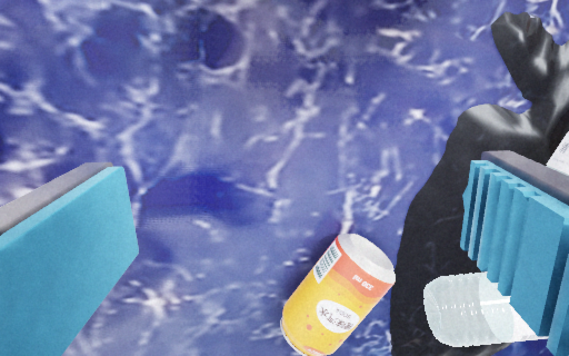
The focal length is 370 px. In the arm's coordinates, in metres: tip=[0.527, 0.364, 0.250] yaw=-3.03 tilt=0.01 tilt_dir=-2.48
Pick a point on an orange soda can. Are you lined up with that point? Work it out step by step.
Orange soda can: pixel (348, 277)
Spot straight below the gripper: (289, 91)
Gap right in the picture ≈ 0.045 m
Gap up in the picture ≈ -0.154 m
Picture right, in the arm's axes = (cos(yaw), sin(yaw)) = (cos(-3.03), sin(-3.03)) = (-0.994, -0.111)
Picture up, in the arm's axes = (-sin(yaw), cos(yaw)) = (0.111, -0.994)
Move = gap right · picture right + gap up · picture up = 0.045 · (-0.994, -0.111) + (-0.154) · (0.111, -0.994) = (-0.062, 0.148) m
Goal = tip + move = (0.527, 0.364) + (-0.062, 0.148) = (0.465, 0.512) m
Length of the move = √((-0.062)² + 0.148²) = 0.160 m
Lined up (within 0.02 m)? 0.160 ≥ 0.02, so no
